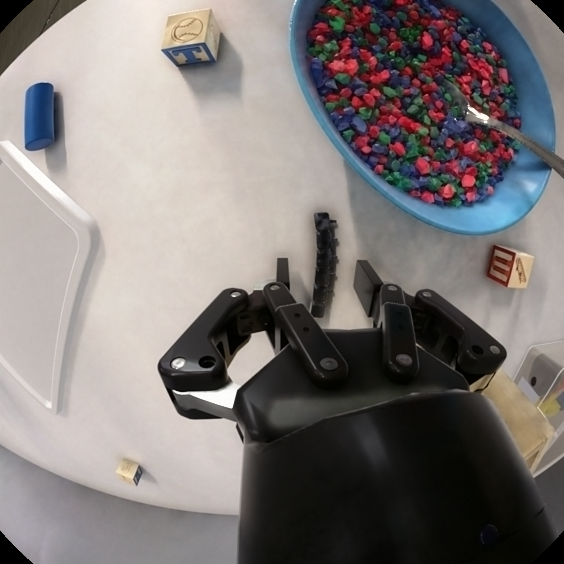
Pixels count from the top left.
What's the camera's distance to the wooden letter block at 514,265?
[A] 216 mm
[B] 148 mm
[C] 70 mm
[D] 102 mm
[B] 148 mm
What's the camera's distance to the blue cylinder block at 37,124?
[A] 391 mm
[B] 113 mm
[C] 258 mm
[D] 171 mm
[B] 113 mm
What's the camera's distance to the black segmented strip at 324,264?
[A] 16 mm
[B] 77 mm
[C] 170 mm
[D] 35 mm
[C] 170 mm
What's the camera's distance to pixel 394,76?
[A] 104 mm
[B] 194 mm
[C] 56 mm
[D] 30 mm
[A] 104 mm
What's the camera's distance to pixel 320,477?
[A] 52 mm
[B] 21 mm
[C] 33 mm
[C] 33 mm
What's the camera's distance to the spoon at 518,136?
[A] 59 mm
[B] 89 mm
[B] 89 mm
